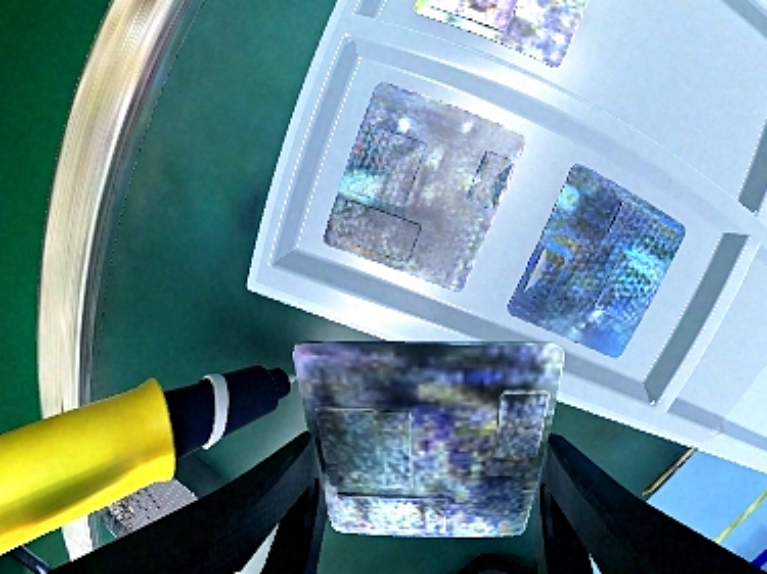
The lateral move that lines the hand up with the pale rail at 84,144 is 167 mm to the left.
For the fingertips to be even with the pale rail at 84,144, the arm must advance 85 mm.
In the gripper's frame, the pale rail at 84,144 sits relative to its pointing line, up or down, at 91 mm up.
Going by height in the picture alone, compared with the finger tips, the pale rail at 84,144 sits higher.
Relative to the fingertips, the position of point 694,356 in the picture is higher.
